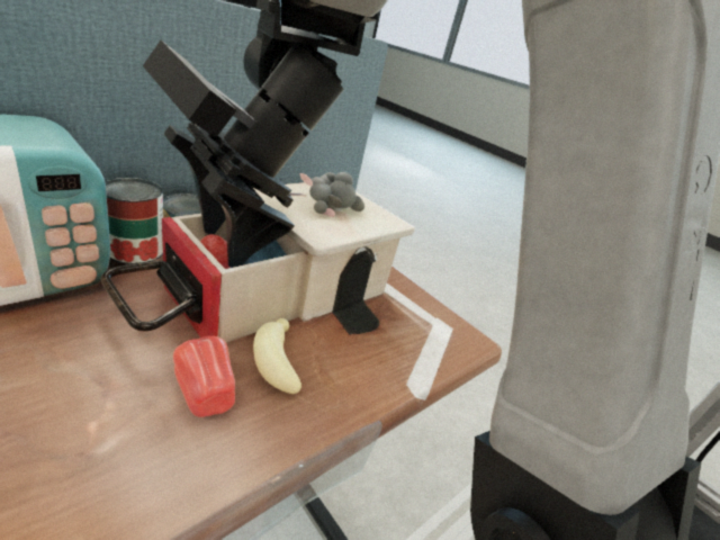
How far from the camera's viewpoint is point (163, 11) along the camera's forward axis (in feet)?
1.472

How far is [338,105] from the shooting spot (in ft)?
2.157

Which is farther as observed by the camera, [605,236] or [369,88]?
[369,88]

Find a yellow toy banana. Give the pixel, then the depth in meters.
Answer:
(282, 372), 0.372 meters

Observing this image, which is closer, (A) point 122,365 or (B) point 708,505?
(A) point 122,365

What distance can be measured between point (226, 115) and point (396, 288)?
340 mm

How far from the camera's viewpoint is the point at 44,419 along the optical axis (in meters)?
0.311

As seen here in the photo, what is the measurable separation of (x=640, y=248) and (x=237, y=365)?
348mm

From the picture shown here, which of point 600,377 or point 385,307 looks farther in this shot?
point 385,307

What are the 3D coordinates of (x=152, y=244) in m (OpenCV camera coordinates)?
(-0.246, -0.030, 0.494)

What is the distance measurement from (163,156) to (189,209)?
0.246 ft

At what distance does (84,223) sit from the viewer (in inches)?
15.69

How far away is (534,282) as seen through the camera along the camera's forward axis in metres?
0.166

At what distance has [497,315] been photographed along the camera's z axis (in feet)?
6.061

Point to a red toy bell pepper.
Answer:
[209,371]

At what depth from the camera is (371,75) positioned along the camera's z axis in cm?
67.0

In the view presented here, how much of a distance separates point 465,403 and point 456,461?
23.2 cm

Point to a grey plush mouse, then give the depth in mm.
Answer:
[329,190], 476 mm

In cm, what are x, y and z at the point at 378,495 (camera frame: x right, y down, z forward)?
(4.6, 55.4, 102.4)

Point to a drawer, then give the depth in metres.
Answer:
[192, 280], 0.393 metres

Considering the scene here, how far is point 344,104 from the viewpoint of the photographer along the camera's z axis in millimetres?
665
